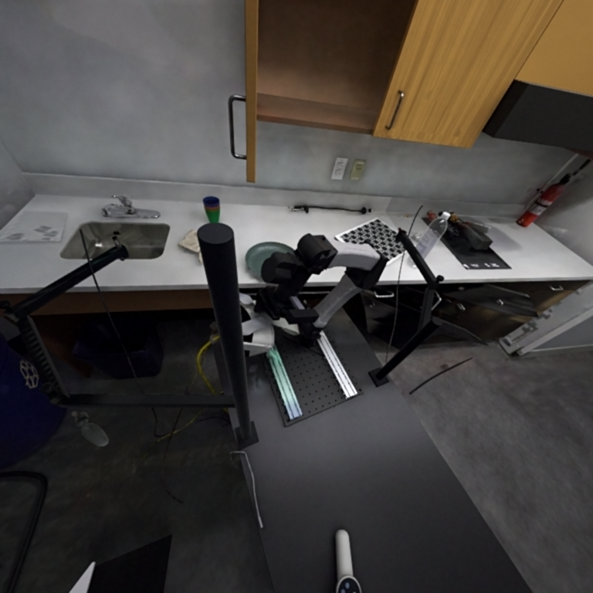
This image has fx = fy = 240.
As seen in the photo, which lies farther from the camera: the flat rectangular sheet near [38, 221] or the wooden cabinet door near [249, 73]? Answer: the flat rectangular sheet
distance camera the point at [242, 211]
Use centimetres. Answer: 134.4 cm
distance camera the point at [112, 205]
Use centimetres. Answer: 98.2 cm
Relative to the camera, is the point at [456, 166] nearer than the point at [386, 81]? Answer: no
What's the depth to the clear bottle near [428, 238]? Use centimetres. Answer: 109.8 cm
